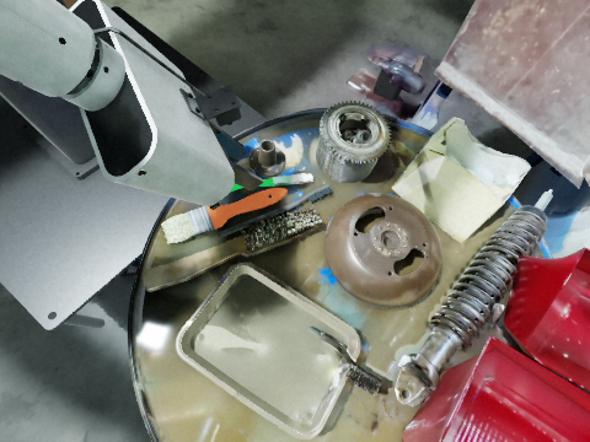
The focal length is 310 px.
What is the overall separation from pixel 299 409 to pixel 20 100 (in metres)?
0.574

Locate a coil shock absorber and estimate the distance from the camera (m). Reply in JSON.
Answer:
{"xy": [464, 308], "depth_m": 0.362}

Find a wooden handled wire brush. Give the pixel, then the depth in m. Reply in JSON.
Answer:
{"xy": [282, 225], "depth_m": 0.390}

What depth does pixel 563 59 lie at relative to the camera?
44.4 cm

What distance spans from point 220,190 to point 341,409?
0.909ft

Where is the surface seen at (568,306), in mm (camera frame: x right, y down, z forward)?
(318, 99, 335)

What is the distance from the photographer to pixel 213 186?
0.822 feet

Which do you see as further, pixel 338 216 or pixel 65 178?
pixel 65 178

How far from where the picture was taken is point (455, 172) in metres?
0.424

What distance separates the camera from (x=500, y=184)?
429 millimetres

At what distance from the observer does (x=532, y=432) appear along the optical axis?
0.299m

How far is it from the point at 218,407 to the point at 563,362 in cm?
36.7

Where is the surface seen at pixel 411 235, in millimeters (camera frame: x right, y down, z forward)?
(152, 18, 391)

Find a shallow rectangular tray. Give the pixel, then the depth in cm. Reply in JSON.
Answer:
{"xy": [285, 360], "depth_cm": 34.7}

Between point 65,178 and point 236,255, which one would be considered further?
point 65,178

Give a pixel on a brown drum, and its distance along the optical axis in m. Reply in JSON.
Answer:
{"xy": [350, 252], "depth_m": 0.379}

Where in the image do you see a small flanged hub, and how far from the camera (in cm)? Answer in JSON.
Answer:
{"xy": [266, 163], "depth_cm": 45.2}

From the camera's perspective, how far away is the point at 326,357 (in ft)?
1.152

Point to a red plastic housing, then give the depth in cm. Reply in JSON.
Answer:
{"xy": [569, 329], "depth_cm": 32.4}

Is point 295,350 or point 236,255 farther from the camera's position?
point 236,255

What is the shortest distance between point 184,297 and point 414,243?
293 mm

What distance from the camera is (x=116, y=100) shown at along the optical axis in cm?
21.3

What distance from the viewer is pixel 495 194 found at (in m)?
0.416
